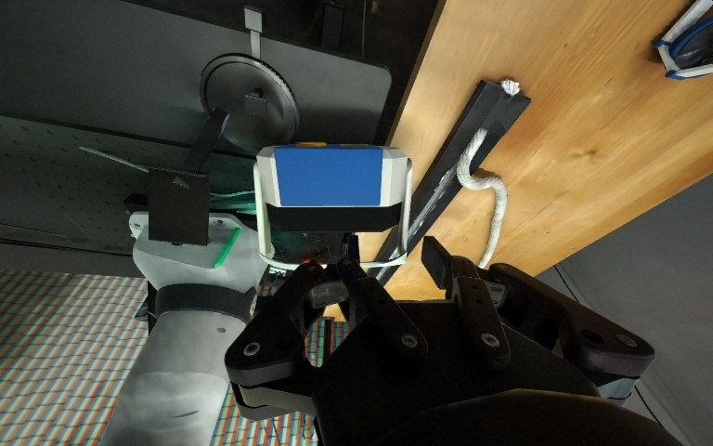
Input: camera to the white braided cord at 465,177 distance pls
Roughly is fine.
Output: 34 cm.
Input: I'd like to know the distance between the white braided cord at 465,177 and the point at 576,9. Roughly is fine.
Output: 20 cm.
Input: how far away is the point at 246,98 from the black channel strip at 426,204
Roughly is fine.
Output: 33 cm.
Input: depth of the point at 698,119
Roughly is fine.
Output: 32 cm.
Input: Find the distance between the point at 80,78 and the point at 95,23. Roughly is fine.
Output: 7 cm.
Input: does the camera sit more than 32 cm from the black channel strip at 426,204
Reply YES or NO.
Output: YES.
